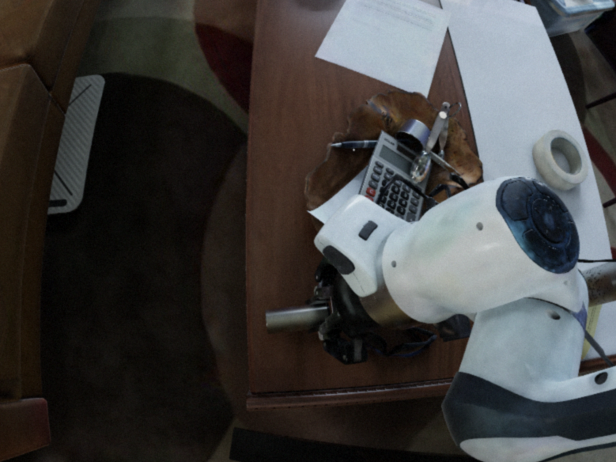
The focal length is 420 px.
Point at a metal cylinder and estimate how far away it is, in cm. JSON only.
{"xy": [296, 320], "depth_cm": 51.1}
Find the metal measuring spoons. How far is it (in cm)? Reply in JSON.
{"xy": [417, 172], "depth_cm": 60.1}
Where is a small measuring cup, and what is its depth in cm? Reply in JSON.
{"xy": [417, 126], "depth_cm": 59.8}
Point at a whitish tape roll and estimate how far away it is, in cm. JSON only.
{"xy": [581, 165], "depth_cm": 69.3}
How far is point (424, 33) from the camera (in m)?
0.727
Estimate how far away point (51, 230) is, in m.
0.902
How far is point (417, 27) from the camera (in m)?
0.728
